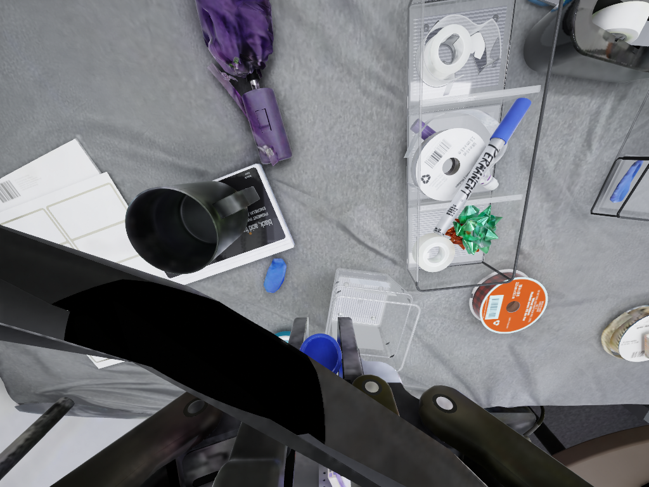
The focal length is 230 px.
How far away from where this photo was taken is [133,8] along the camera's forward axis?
247 millimetres

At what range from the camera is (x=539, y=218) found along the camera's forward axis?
327 millimetres

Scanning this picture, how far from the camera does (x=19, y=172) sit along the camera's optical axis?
0.297 meters

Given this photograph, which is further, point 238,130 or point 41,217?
point 41,217

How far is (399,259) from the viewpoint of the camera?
13.56 inches

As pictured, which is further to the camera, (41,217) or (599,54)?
(41,217)

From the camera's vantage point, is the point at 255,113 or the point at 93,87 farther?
the point at 93,87

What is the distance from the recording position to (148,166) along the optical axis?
0.983 feet

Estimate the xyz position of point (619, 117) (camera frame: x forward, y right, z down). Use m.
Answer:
(0.286, 0.371, -0.158)

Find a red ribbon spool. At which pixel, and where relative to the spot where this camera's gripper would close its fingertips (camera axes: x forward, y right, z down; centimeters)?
(495, 309), offset (23.5, 26.2, 5.5)

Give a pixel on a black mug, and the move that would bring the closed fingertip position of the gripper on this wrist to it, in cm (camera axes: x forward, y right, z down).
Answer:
(173, 242), offset (13.8, -16.4, -4.7)

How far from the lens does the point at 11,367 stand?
0.406m

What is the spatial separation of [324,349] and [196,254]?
8.73 inches

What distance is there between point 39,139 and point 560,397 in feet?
3.082

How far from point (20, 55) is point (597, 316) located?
88.2 centimetres

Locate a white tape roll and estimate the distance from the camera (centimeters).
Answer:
(451,30), 23.6 centimeters

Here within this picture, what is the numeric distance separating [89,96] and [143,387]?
473 millimetres

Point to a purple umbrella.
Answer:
[231, 40]

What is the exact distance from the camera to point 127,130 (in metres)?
0.285

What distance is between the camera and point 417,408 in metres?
0.065

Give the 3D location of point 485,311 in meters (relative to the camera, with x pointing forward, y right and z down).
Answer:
(0.347, 0.245, 0.104)
